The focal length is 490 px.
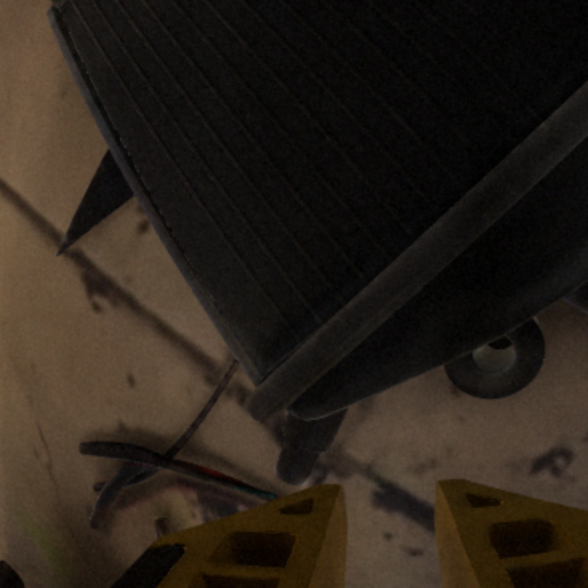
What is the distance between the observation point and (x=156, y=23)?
4.57 inches

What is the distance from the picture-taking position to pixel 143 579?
56 millimetres

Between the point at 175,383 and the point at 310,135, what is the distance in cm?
10.7

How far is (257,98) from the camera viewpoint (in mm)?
103

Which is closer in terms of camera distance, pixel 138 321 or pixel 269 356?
pixel 269 356

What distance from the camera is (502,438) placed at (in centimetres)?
11.9

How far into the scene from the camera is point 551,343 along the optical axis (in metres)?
0.11

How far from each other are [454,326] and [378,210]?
0.086ft

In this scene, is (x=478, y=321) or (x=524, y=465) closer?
(x=478, y=321)

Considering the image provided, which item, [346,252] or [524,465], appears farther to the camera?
[524,465]

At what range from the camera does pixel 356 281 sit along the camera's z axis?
9.6 cm

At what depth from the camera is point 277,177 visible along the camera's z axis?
0.10 metres

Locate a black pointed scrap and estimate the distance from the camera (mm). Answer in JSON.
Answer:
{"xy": [103, 191], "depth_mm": 176}

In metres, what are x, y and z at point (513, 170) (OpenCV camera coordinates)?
(0.035, -0.020, 0.072)

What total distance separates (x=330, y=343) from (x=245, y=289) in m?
0.03

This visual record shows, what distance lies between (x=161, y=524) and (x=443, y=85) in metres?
0.18

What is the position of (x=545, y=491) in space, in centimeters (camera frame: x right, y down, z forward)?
(6.7, 5.5, 11.4)

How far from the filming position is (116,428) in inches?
7.43
